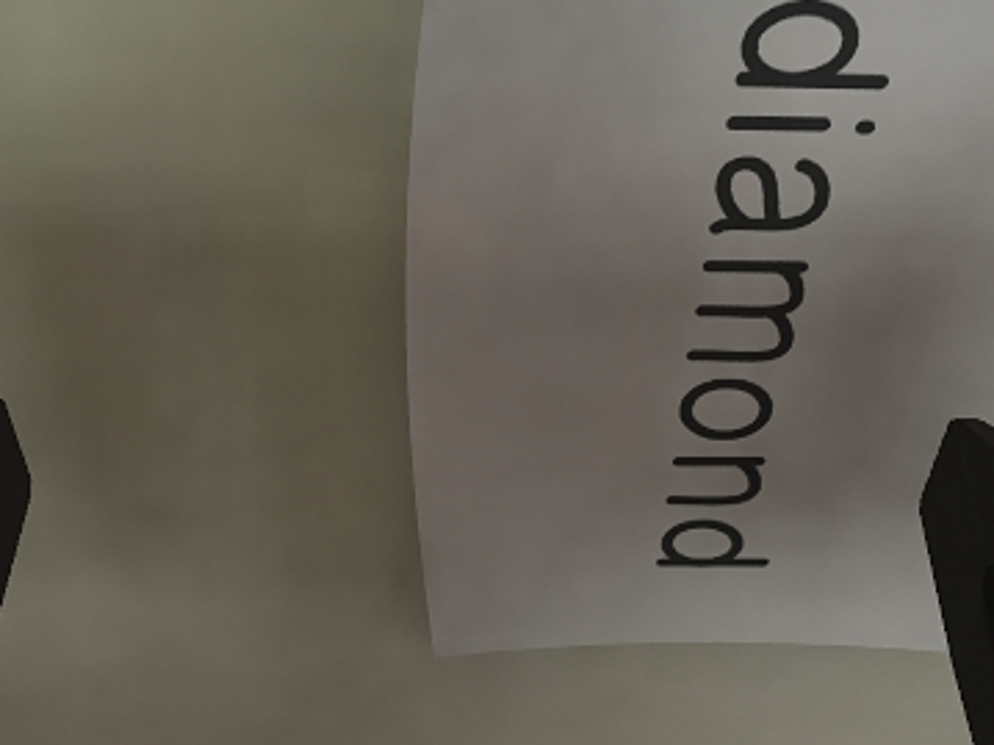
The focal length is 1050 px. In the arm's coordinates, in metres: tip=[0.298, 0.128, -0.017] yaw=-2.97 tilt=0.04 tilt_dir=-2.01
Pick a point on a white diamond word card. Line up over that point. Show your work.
White diamond word card: pixel (898, 150)
Where the gripper would land: (476, 292)
Offset right in the picture ≈ 0.050 m
Offset up in the picture ≈ 0.022 m
Picture right, in the arm's axes = (cos(yaw), sin(yaw)) = (cos(-2.97), sin(-2.97)) = (-0.985, -0.171)
Picture up, in the arm's axes = (-sin(yaw), cos(yaw)) = (0.171, -0.985)
Move = offset right × picture right + offset up × picture up = 0.050 × (-0.985, -0.171) + 0.022 × (0.171, -0.985) = (-0.045, -0.030) m
Target = tip + move = (0.298, 0.128) + (-0.045, -0.030) = (0.253, 0.098) m
Distance to move = √((-0.045)² + (-0.030)²) = 0.054 m
Lined up to begin with (within 0.02 m)? 0.054 ≥ 0.02, so no
